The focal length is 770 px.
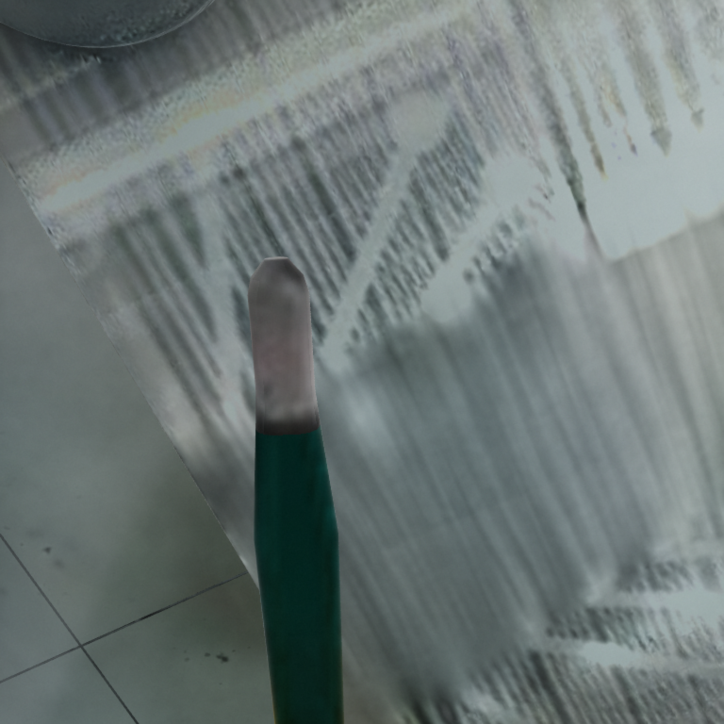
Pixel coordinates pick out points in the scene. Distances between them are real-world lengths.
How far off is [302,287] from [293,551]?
0.026 meters

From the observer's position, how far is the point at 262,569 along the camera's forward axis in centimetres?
7.6

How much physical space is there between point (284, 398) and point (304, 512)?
1.2 cm

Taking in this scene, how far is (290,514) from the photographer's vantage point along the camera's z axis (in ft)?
0.242

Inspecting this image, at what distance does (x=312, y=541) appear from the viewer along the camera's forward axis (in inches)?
2.95

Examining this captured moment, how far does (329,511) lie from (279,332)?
0.019 meters

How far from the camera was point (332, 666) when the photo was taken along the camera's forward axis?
0.263ft

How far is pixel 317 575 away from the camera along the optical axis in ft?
0.250

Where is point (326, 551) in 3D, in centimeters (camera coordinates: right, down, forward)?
(-0.3, 1.9, 7.6)

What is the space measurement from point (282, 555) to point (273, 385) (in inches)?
0.70

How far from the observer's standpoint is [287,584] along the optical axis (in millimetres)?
76

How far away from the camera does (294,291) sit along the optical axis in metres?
0.067

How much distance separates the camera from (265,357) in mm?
69

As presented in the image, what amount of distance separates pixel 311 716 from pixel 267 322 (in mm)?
44

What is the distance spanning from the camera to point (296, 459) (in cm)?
7.2

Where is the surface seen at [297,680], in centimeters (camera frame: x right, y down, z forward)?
(-0.7, 3.3, 8.0)

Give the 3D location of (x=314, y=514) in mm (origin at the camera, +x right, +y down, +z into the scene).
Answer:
(-5, 15, 74)
